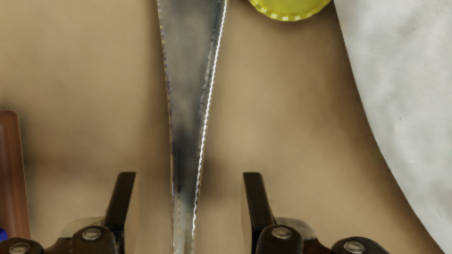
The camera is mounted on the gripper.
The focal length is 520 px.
pixel (175, 100) sideways correction:
left: 0.5 centimeters
pixel (48, 190) sideways correction:
left: 5.7 centimeters
hand-cam up/down offset from the gripper axis to the fork near (191, 63):
up: 4.7 centimeters
